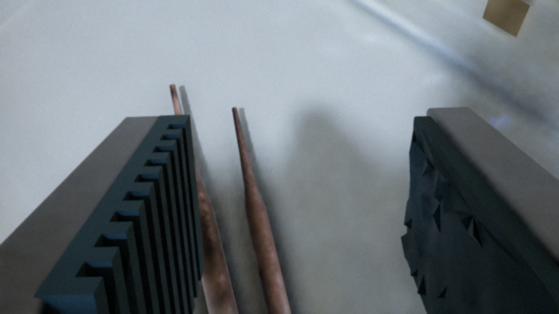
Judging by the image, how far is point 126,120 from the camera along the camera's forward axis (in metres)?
0.072

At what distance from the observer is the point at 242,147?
0.140m

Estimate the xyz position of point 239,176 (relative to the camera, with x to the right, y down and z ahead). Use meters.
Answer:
(-0.011, 0.005, 0.143)

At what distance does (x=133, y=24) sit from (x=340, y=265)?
0.097 metres

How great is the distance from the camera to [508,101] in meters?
0.138

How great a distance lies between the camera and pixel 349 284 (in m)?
0.129

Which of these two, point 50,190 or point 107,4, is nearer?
point 50,190

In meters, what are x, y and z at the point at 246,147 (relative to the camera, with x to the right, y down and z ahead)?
(-0.009, -0.003, 0.146)

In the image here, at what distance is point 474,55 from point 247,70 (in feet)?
0.202

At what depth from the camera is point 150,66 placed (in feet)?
0.524

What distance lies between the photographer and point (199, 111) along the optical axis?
15.2 cm

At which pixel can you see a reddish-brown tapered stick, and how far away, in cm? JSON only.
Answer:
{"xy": [255, 202], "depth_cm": 13.3}

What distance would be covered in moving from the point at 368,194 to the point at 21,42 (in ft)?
0.390

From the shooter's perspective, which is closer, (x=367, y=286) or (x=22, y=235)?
(x=22, y=235)

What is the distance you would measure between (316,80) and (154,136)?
91mm

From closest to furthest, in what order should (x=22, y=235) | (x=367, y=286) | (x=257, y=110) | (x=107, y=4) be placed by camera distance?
(x=22, y=235) → (x=367, y=286) → (x=257, y=110) → (x=107, y=4)

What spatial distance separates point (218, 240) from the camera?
13.1 centimetres

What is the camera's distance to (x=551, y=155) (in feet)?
0.436
